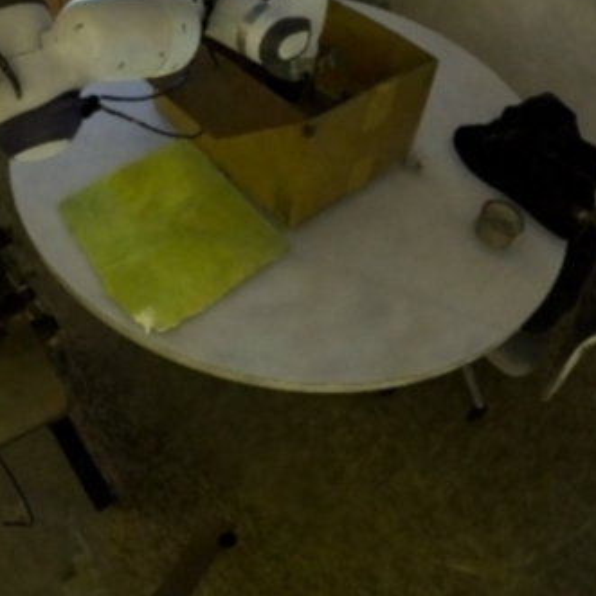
Query: In terms of depth, which comes first from the camera: the black cloth near (562, 186) or point (560, 451)?
(A) point (560, 451)
(B) the black cloth near (562, 186)
Result: (B)
Query: depth from camera for point (515, 425)
(A) 0.62 m
(B) 1.59 m
(C) 0.99 m
Result: (B)
Query: Compare the depth of the yellow-green towel near (177, 224) and point (126, 544); which is closer to the camera?
(A) point (126, 544)
(B) the yellow-green towel near (177, 224)
Result: (B)
